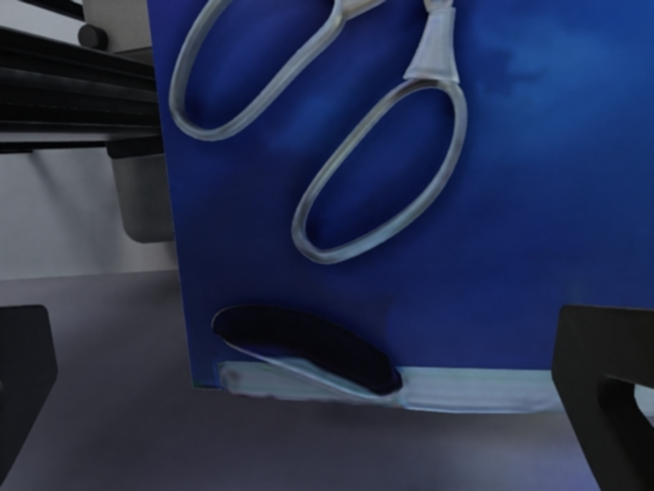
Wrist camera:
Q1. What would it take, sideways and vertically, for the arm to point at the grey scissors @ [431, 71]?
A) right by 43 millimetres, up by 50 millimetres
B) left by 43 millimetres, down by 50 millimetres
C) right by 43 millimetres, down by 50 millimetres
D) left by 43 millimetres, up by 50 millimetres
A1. A

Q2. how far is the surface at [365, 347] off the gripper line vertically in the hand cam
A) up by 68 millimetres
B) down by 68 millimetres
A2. B

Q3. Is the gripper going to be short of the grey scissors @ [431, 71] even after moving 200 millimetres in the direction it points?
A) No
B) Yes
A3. A

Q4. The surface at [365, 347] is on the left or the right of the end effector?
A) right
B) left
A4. A

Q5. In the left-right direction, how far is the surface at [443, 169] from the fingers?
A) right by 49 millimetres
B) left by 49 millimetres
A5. A

